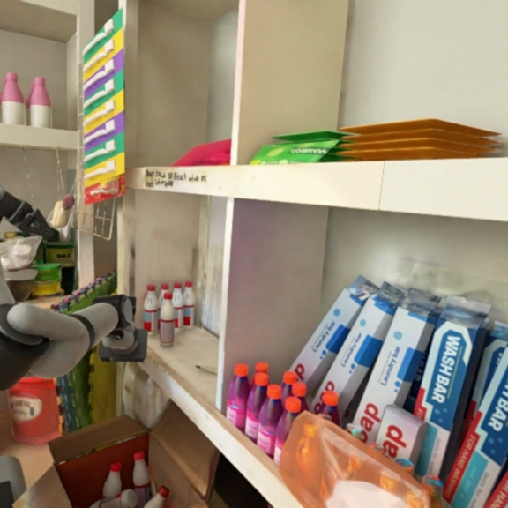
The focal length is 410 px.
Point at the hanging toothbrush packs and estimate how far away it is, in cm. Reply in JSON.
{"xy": [105, 99], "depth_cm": 102.7}
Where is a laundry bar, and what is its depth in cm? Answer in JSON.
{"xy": [354, 299], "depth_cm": 71.7}
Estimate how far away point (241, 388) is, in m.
0.735
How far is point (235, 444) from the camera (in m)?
0.701
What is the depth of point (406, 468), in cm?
51.6
